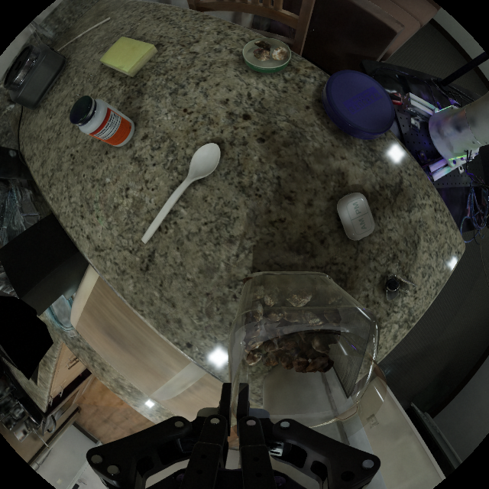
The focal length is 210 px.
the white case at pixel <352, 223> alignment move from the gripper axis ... 14.3 centimeters right and 14.0 centimeters up
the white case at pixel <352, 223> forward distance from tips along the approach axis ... 10.9 centimeters
